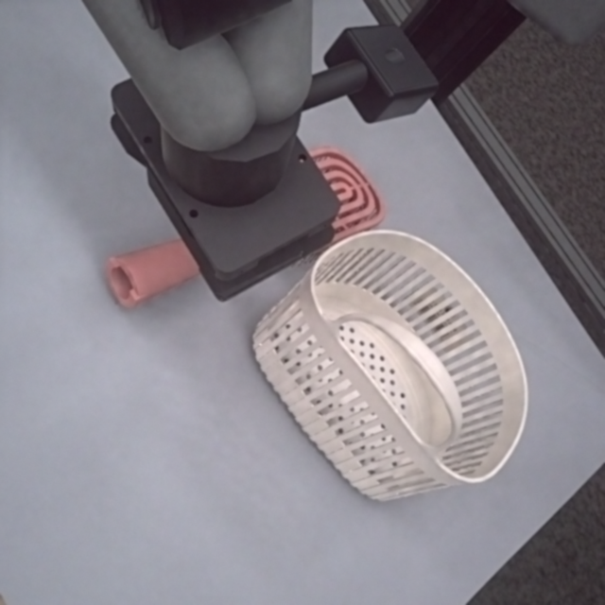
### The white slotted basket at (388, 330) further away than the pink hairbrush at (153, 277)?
no

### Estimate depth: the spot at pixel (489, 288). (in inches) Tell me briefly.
Maybe 24.2 inches.

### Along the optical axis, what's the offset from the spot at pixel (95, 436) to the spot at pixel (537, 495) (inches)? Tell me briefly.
Just about 5.1 inches.

